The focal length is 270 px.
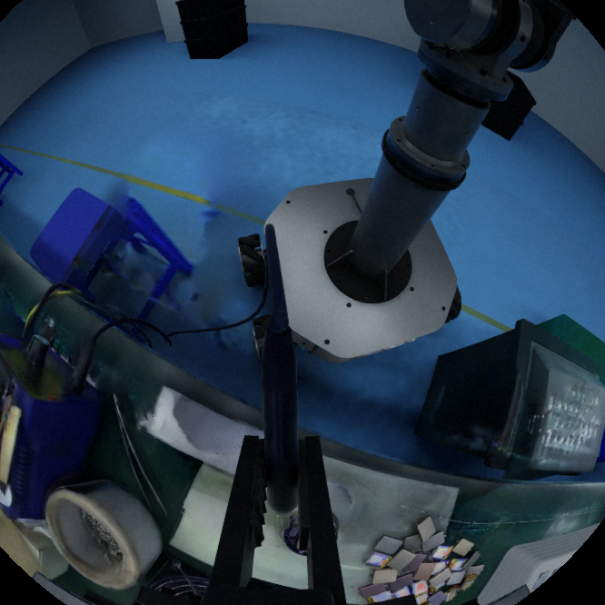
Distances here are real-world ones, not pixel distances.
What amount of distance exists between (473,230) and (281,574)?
1.464 m

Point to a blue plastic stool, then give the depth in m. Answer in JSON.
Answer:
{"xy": [73, 227], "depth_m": 0.563}

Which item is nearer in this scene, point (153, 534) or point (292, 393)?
point (292, 393)

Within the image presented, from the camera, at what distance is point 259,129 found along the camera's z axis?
4.263 ft

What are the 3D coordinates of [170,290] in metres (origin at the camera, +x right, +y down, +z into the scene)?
(-0.532, -0.044, 0.998)

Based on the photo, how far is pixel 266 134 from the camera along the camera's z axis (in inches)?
50.56

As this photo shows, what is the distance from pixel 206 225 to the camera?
42.97 inches

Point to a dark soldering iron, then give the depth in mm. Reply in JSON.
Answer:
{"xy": [282, 458], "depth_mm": 90}

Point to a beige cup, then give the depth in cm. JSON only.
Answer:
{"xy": [83, 501], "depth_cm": 11.8}

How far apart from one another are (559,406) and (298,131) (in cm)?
162.9

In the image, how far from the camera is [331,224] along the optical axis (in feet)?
2.440

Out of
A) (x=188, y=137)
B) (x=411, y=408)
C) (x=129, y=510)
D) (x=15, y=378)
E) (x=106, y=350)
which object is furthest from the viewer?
(x=188, y=137)

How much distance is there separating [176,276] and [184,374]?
92.2 centimetres

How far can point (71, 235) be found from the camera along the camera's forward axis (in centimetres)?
55.5

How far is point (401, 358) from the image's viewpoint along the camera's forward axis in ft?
3.133

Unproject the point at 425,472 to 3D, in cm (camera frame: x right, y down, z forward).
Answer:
(11.0, 15.2, 19.0)

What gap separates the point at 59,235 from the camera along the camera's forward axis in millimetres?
554

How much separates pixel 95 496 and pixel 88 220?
73.6 cm

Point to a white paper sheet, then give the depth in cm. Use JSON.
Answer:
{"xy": [176, 421], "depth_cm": 19.4}

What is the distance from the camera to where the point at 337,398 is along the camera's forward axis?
90.6cm

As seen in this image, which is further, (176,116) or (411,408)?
(176,116)
